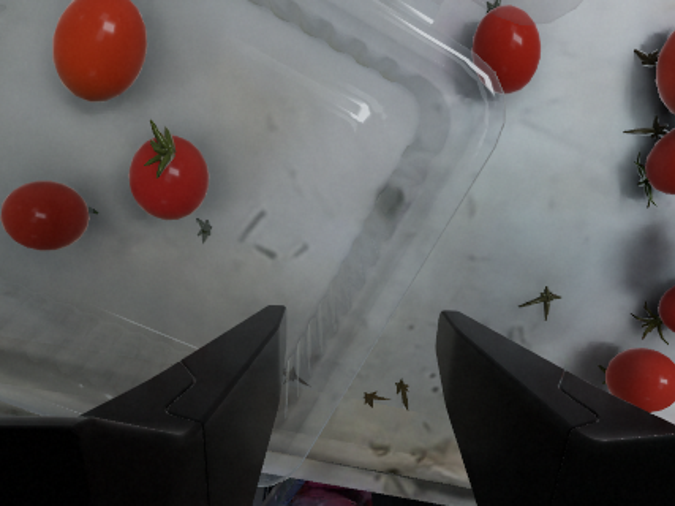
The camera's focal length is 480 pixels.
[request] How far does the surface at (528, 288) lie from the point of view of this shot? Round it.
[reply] 0.21 meters
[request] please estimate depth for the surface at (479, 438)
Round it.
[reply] 0.08 meters
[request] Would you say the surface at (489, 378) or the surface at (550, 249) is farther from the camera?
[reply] the surface at (550, 249)
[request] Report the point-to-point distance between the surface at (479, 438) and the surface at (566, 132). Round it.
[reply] 0.14 meters
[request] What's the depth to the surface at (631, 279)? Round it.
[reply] 0.20 meters
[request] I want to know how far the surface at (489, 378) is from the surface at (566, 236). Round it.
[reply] 0.14 meters
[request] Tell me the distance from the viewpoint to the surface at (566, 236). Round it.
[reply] 0.20 meters
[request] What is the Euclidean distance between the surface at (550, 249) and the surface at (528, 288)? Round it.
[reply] 0.02 meters
